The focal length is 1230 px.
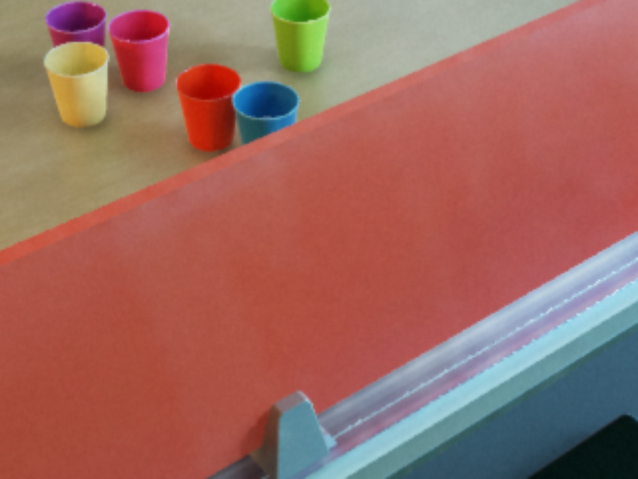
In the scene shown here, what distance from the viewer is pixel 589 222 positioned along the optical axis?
1.154 metres

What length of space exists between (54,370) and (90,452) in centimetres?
9.7

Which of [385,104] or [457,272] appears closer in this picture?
[385,104]

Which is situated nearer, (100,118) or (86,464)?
(86,464)

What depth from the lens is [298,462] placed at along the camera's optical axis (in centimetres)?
101.4

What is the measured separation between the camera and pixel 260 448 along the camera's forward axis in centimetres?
101.5

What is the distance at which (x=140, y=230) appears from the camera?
78.2 centimetres

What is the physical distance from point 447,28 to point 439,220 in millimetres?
725

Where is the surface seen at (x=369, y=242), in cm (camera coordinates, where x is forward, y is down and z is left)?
(94.8, 0.2, -3.9)

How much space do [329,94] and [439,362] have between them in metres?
0.521

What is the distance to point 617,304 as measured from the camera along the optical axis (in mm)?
1208

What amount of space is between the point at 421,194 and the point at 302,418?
0.675ft

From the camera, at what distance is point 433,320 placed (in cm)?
107.4

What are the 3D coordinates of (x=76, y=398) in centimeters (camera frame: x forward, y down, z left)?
(83.3, 10.7, 16.4)

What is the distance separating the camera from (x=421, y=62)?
1.597m

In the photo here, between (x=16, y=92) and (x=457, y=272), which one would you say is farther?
(x=16, y=92)

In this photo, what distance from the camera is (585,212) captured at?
1.138 meters
